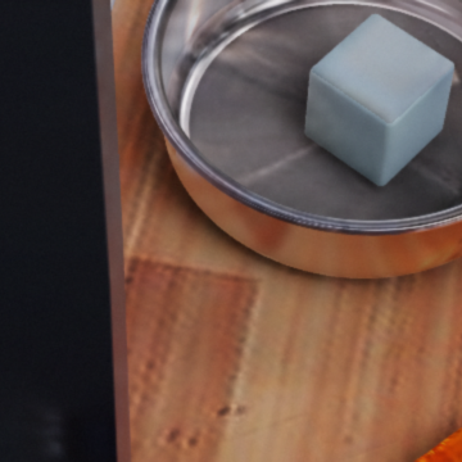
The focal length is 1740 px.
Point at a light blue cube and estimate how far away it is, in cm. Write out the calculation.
Position in the image: (385, 67)
Edges: (337, 156), (418, 40)
Apparent span = √((418 − 337)² + (156 − 40)²) = 141 px
Actual span ≈ 3.3 cm
Distance from the camera = focal length × actual span / apparent span = 1740 × 3.3 / 141 = 40.7 cm
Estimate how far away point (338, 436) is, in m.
0.372
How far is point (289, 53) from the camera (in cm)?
42.9
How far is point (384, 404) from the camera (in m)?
0.377
